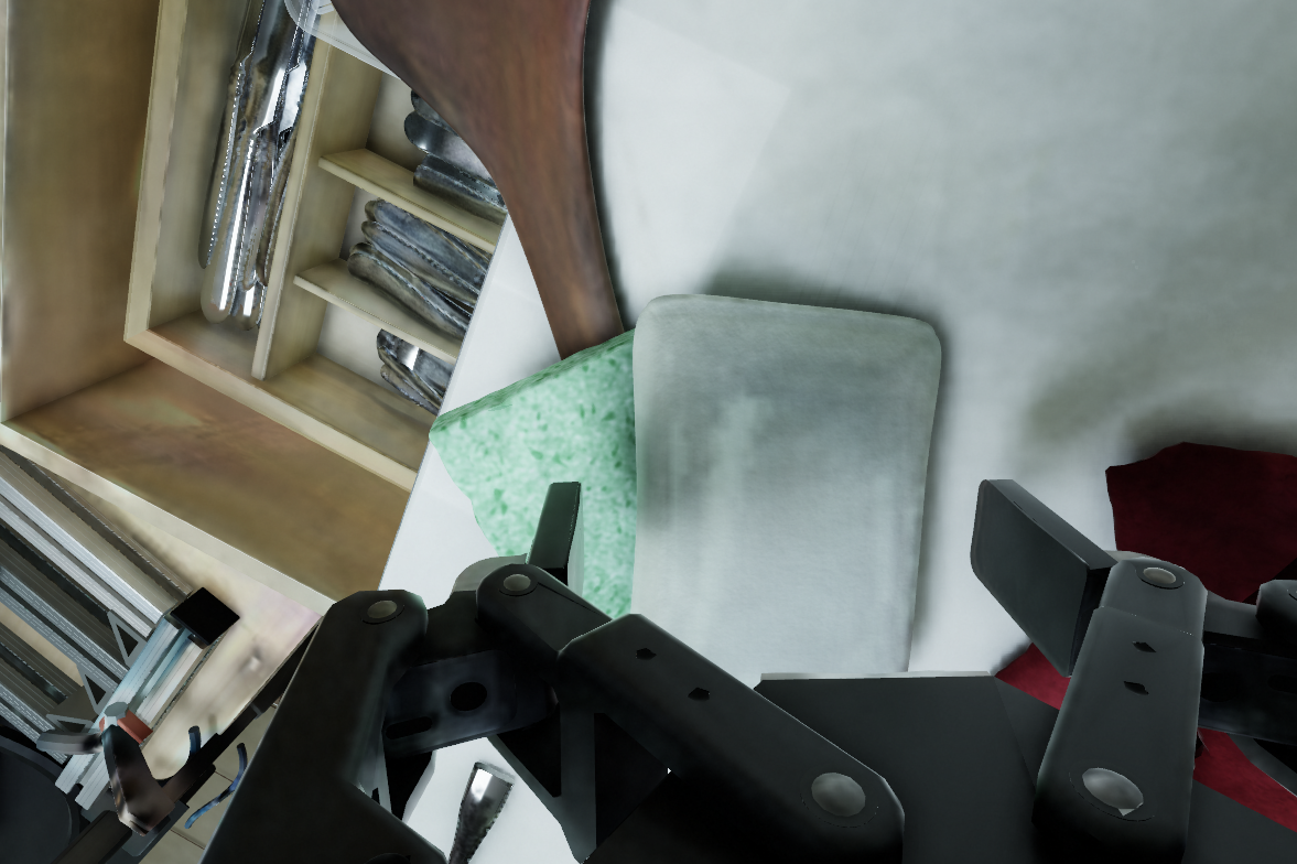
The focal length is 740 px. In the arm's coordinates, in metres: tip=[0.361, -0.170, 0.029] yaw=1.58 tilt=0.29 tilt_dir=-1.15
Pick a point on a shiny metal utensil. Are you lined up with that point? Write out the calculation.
Shiny metal utensil: pixel (472, 812)
Going straight down, the gripper lands at: (772, 471)
Error right in the picture ≈ -0.096 m
Error up in the picture ≈ -0.155 m
Picture right, in the arm's axes = (cos(yaw), sin(yaw)) = (cos(1.58), sin(1.58)) = (-0.009, 1.000)
Picture up, in the arm's axes = (-sin(yaw), cos(yaw)) = (-1.000, -0.009)
Move = error right * picture right + error up * picture up = -0.096 * (-0.009, 1.000) + (-0.155) * (-1.000, -0.009) = (0.156, -0.095) m
Goal = tip + move = (0.361, -0.170) + (0.156, -0.095) = (0.517, -0.265) m
Length of the move = sqrt(0.156^2 + (-0.095)^2) = 0.183 m
Lined up (within 0.02 m)? 0.183 >= 0.02, so no
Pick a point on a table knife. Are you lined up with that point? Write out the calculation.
Table knife: pixel (259, 112)
Going straight down, the gripper lands at: (772, 471)
Error right in the picture ≈ -0.280 m
Error up in the picture ≈ 0.071 m
Picture right, in the arm's axes = (cos(yaw), sin(yaw)) = (cos(1.58), sin(1.58)) = (-0.009, 1.000)
Picture up, in the arm's axes = (-sin(yaw), cos(yaw)) = (-1.000, -0.009)
Move = error right * picture right + error up * picture up = -0.280 * (-0.009, 1.000) + 0.071 * (-1.000, -0.009) = (-0.068, -0.281) m
Goal = tip + move = (0.361, -0.170) + (-0.068, -0.281) = (0.293, -0.451) m
Length of the move = sqrt((-0.068)^2 + (-0.281)^2) = 0.289 m
Lined up (within 0.02 m)? 0.289 >= 0.02, so no
